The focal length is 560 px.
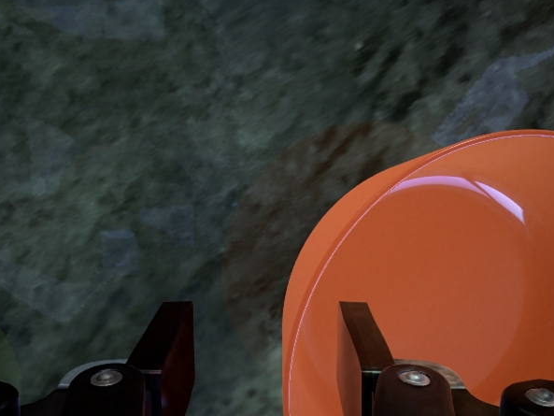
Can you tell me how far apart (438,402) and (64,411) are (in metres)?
0.055

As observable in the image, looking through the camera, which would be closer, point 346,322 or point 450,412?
point 450,412

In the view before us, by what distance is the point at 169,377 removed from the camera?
106 millimetres

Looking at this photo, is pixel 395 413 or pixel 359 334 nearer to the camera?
pixel 395 413

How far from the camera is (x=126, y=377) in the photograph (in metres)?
0.090

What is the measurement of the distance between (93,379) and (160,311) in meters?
0.036

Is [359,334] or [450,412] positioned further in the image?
[359,334]

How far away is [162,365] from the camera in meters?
0.100

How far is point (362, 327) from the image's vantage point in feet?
0.383

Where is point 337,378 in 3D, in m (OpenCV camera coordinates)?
(0.015, 0.041, 0.135)

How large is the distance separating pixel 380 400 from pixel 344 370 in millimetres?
38

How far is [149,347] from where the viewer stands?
0.108 meters

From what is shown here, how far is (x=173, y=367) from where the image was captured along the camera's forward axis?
109 mm

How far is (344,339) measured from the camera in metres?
0.119

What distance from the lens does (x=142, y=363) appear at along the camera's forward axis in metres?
0.101

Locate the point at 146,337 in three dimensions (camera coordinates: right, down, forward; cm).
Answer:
(-2.6, 2.6, 11.2)

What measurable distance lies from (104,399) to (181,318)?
0.127ft

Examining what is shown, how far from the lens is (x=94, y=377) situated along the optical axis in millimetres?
90

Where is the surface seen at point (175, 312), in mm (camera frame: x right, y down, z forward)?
(-23, 24, 125)

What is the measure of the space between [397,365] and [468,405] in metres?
0.013
